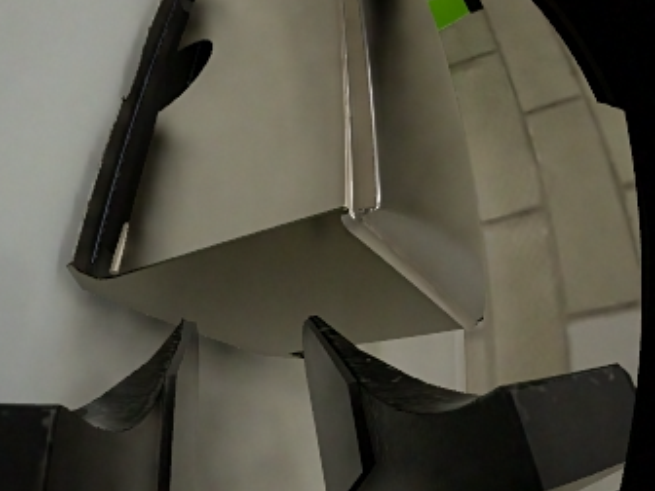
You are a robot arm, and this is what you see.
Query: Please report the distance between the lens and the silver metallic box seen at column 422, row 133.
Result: About 15.9 centimetres.
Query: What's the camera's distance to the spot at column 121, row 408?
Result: About 7.6 centimetres.
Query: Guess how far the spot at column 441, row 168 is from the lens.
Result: About 16.1 centimetres.
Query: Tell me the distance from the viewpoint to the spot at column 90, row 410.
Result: About 7.3 centimetres.
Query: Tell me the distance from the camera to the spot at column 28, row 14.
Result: About 19.8 centimetres.
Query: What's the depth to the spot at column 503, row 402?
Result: About 4.3 centimetres.
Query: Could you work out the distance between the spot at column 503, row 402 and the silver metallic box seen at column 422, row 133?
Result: About 12.9 centimetres.
